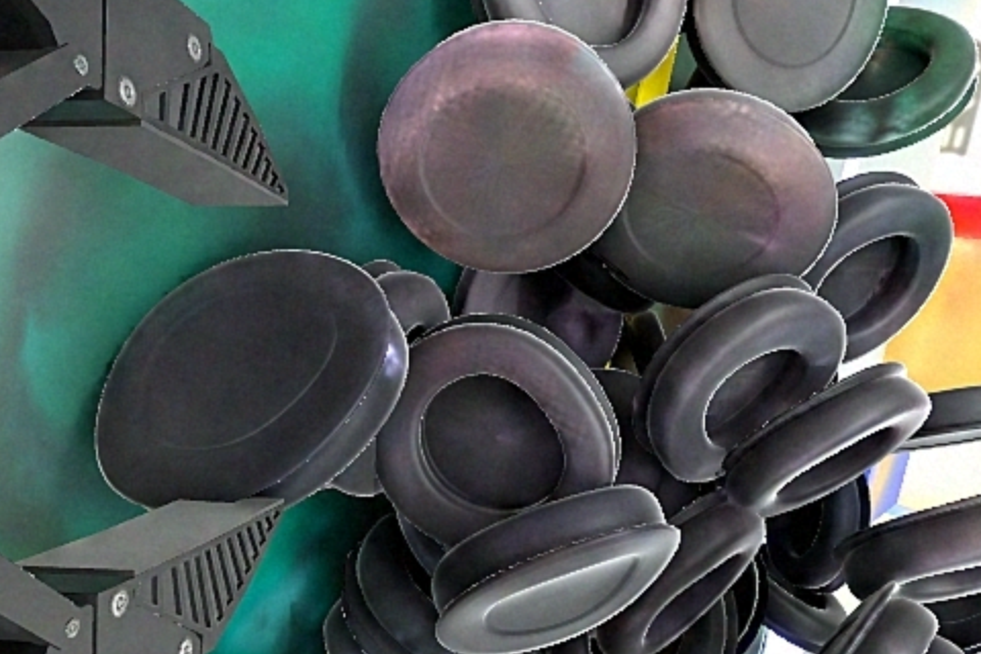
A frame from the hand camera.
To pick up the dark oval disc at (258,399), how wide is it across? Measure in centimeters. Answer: 10 centimeters
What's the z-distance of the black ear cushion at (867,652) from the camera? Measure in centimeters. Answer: 23 centimeters
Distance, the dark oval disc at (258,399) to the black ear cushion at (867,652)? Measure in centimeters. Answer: 21 centimeters
